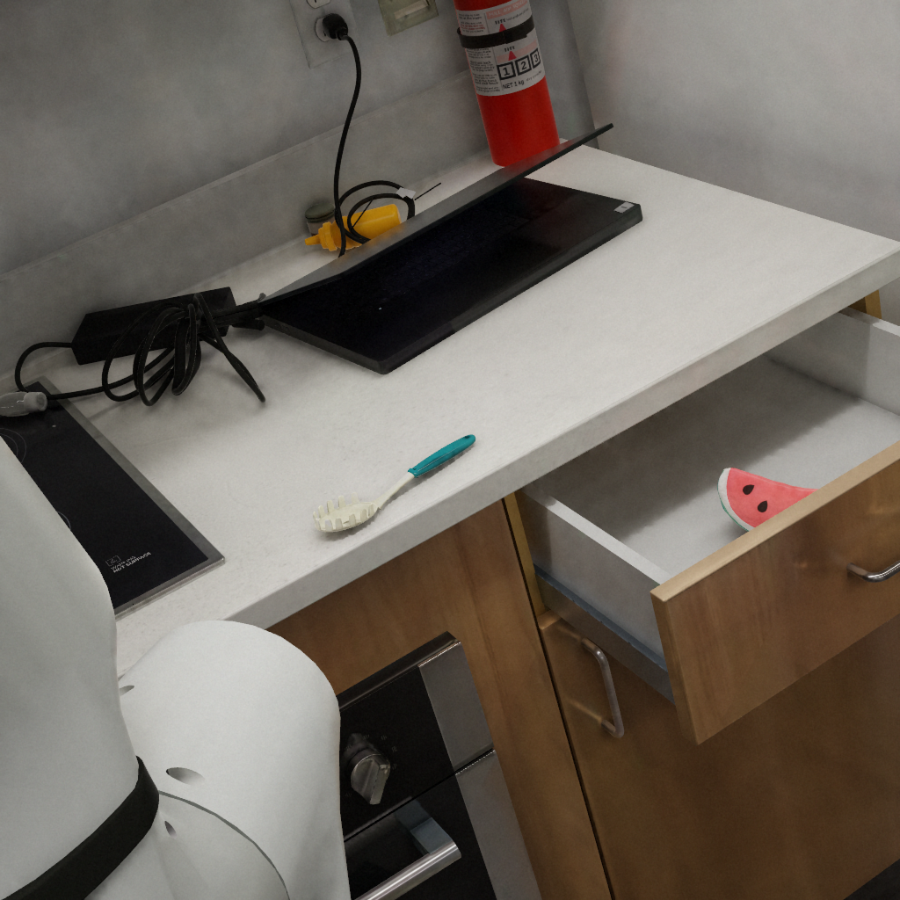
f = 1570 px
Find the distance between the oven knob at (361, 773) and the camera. 4.3 ft
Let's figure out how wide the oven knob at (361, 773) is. 0.1 ft
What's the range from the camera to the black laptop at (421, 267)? 5.4 ft
